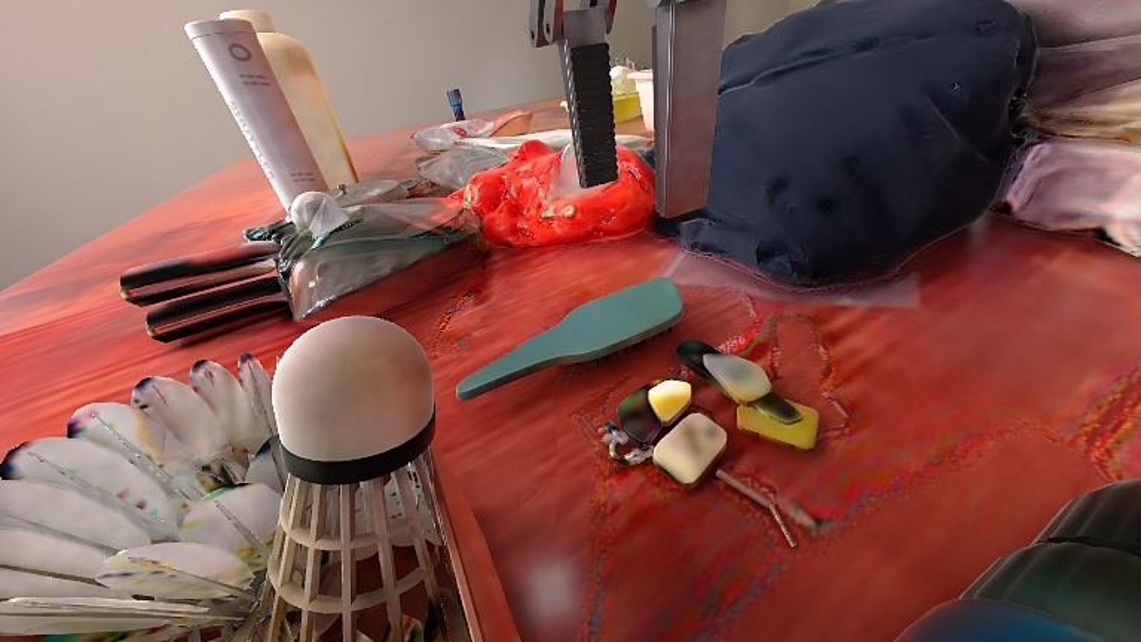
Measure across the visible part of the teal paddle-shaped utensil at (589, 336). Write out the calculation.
True size ≈ 13.2 cm
Endpoints: (459, 398), (680, 294)
Size in the image = √((680 − 459)² + (398 − 294)²) = 244 px
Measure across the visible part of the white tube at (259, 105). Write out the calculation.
True size ≈ 6.9 cm
Endpoints: (236, 118), (283, 92)
Size in the image = √((283 − 236)² + (118 − 92)²) = 54 px
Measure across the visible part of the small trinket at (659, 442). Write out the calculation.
True size ≈ 4.0 cm
Endpoints: (627, 466), (701, 413)
Size in the image = √((701 − 627)² + (466 − 413)²) = 91 px
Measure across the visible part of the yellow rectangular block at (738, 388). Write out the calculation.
True size ≈ 7.6 cm
Endpoints: (680, 343), (814, 448)
Size in the image = √((814 − 680)² + (448 − 343)²) = 170 px
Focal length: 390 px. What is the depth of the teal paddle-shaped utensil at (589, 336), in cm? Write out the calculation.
Distance from the camera = focal length × true size ÷ size in the image = 390 × 13.2 ÷ 244 = 21.1 cm
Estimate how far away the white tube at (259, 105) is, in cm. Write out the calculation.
Distance from the camera = focal length × true size ÷ size in the image = 390 × 6.9 ÷ 54 = 49.8 cm
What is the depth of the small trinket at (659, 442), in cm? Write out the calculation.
Distance from the camera = focal length × true size ÷ size in the image = 390 × 4.0 ÷ 91 = 17.1 cm
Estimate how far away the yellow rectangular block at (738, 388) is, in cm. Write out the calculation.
Distance from the camera = focal length × true size ÷ size in the image = 390 × 7.6 ÷ 170 = 17.4 cm
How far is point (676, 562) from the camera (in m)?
0.12
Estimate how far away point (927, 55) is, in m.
0.25
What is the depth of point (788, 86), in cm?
30.4
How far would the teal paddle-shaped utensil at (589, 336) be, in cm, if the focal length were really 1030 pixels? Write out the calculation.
Distance from the camera = focal length × true size ÷ size in the image = 1030 × 13.2 ÷ 244 = 55.7 cm
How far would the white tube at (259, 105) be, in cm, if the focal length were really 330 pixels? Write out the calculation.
Distance from the camera = focal length × true size ÷ size in the image = 330 × 6.9 ÷ 54 = 42.2 cm
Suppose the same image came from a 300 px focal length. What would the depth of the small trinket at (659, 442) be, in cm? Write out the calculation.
Distance from the camera = focal length × true size ÷ size in the image = 300 × 4.0 ÷ 91 = 13.2 cm
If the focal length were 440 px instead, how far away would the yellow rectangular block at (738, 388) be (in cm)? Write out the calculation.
Distance from the camera = focal length × true size ÷ size in the image = 440 × 7.6 ÷ 170 = 19.7 cm
